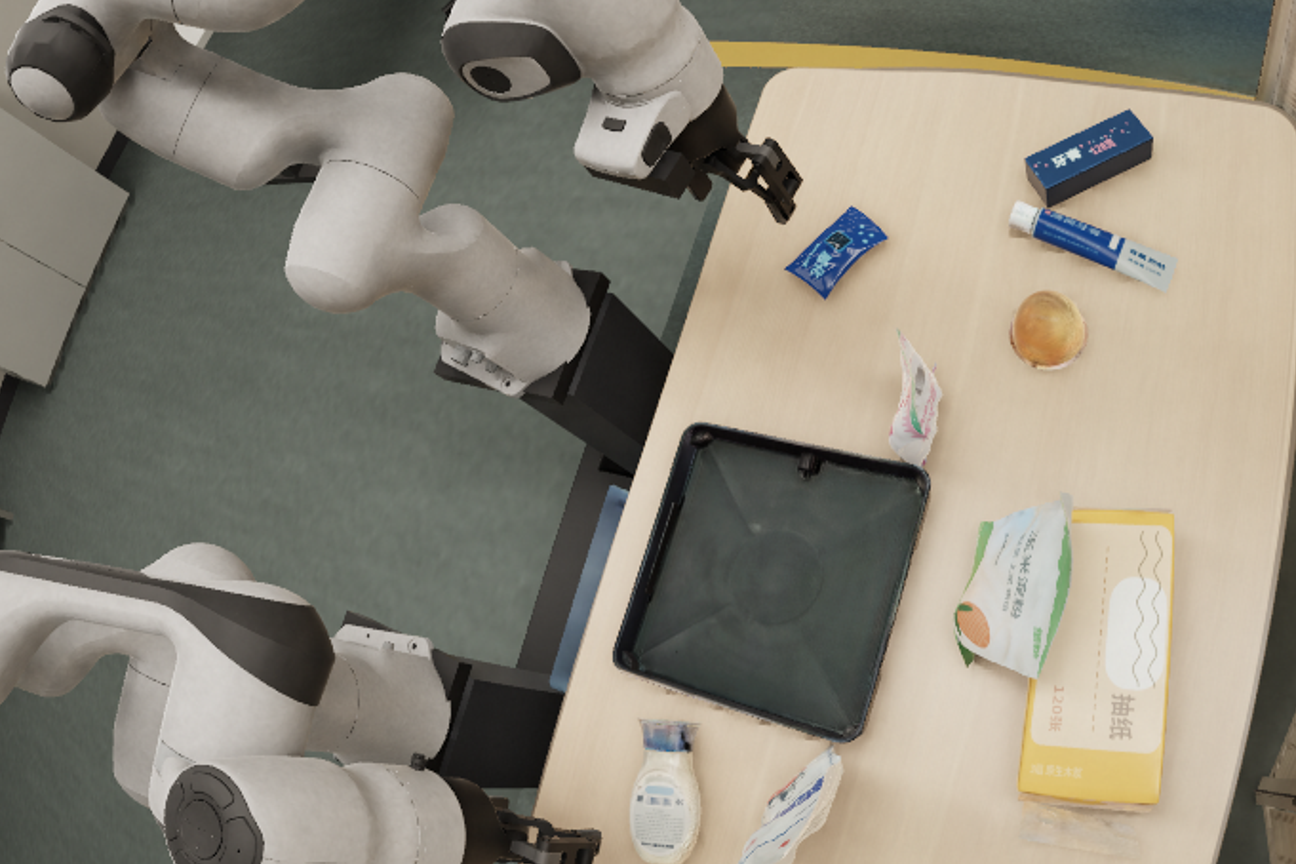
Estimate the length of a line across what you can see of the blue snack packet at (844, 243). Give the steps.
True size ≈ 10.6 cm
Edge pixels: (806, 282), (870, 218)
Size in the image = √((870 - 806)² + (282 - 218)²) = 91 px
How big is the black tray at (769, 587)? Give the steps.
True size ≈ 28.3 cm
Edge pixels: (733, 709), (813, 443)
Size in the image = √((813 - 733)² + (709 - 443)²) = 278 px
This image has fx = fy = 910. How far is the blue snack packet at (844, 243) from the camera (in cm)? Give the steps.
Distance from the camera = focal length × true size / size in the image = 910 × 10.6 / 91 = 106.0 cm
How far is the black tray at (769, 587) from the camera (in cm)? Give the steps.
Distance from the camera = focal length × true size / size in the image = 910 × 28.3 / 278 = 92.6 cm
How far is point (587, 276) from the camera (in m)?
1.096
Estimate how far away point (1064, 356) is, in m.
0.878
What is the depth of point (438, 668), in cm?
100.1
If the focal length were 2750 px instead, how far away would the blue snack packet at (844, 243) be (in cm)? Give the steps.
Distance from the camera = focal length × true size / size in the image = 2750 × 10.6 / 91 = 320.3 cm
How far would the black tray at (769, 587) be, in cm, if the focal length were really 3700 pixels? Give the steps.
Distance from the camera = focal length × true size / size in the image = 3700 × 28.3 / 278 = 376.7 cm
